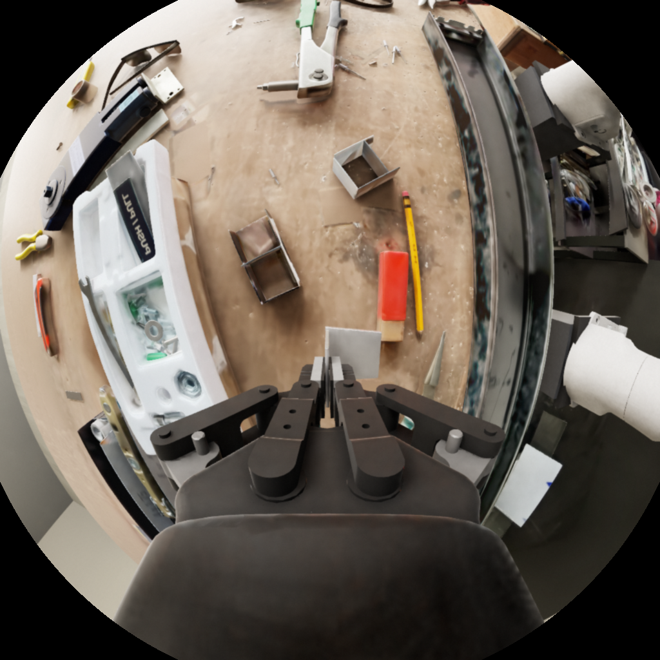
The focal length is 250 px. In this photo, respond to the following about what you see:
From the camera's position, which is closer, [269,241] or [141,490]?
[269,241]

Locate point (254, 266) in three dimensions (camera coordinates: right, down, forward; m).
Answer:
(-0.083, -0.069, 0.259)

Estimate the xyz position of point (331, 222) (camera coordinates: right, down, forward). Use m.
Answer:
(0.002, -0.115, 0.253)

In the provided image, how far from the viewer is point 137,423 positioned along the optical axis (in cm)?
21.4

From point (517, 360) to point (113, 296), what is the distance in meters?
0.505

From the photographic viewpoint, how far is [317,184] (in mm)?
242

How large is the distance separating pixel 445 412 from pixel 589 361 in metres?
0.406

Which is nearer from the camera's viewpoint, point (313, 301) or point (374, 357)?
point (374, 357)

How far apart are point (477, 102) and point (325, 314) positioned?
379mm

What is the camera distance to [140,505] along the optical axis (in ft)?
0.864

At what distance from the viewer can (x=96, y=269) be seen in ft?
0.630

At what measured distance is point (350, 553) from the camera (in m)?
0.018

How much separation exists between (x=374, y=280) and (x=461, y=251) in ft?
0.375

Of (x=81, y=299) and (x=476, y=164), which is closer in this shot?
(x=476, y=164)

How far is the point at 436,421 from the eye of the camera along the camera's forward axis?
0.081 meters

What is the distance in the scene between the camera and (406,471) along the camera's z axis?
0.059 metres

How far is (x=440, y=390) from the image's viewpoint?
300 mm
